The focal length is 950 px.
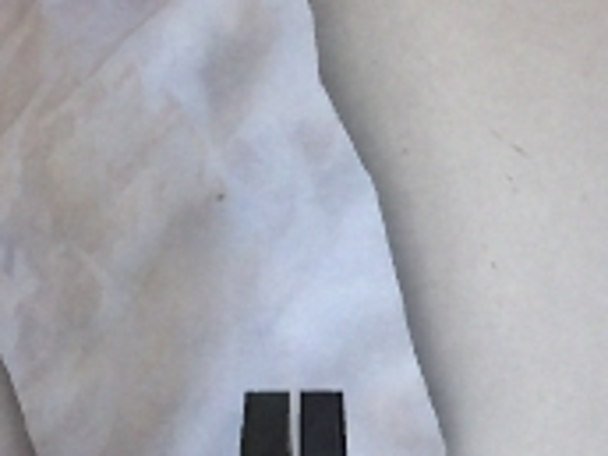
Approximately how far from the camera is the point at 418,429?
231 mm

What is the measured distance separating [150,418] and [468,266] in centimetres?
9.1

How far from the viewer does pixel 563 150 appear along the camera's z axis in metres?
0.250

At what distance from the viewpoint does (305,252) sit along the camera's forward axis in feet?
0.707

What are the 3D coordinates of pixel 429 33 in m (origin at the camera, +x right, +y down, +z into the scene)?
(0.033, -0.050, 0.253)

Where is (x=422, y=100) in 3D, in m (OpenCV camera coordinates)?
(0.031, -0.033, 0.251)

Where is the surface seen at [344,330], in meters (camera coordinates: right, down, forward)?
(0.010, 0.024, 0.222)

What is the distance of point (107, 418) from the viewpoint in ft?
0.721

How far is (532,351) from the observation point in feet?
0.801

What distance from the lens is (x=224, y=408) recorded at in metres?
0.208

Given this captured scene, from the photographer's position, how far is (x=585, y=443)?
0.242 metres

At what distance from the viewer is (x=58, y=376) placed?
231 millimetres

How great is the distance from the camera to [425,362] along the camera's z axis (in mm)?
244
